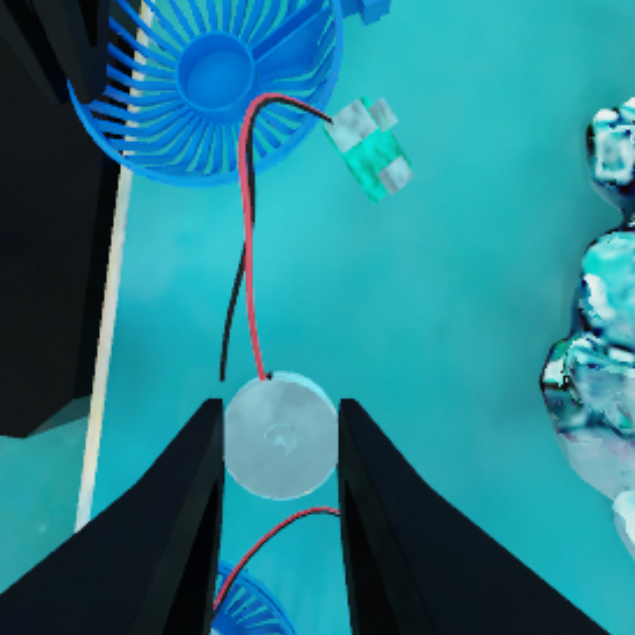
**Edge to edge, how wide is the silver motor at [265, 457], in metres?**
0.022 metres

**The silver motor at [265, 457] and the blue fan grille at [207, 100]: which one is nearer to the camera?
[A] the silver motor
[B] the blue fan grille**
A

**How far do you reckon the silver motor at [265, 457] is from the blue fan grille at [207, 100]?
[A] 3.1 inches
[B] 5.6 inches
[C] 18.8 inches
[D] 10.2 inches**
B

